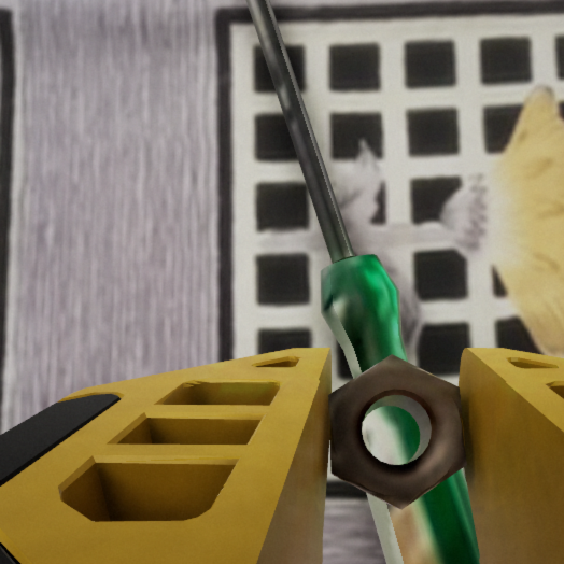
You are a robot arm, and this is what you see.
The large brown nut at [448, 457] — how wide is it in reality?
Roughly 0.021 metres.
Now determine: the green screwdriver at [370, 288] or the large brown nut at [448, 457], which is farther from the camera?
The green screwdriver is deeper.
